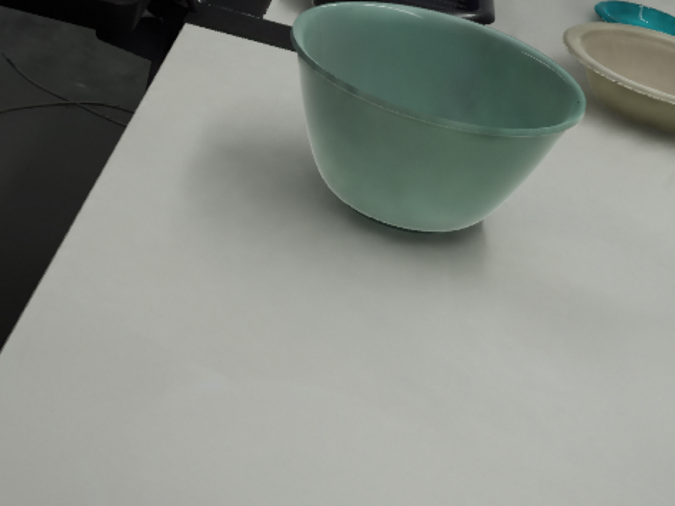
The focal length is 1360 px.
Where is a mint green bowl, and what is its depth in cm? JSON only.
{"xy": [451, 139], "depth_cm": 68.5}
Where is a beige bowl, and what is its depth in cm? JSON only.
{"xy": [645, 62], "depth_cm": 108.6}
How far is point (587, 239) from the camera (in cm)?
80.6
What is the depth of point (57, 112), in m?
2.573
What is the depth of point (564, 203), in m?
0.844
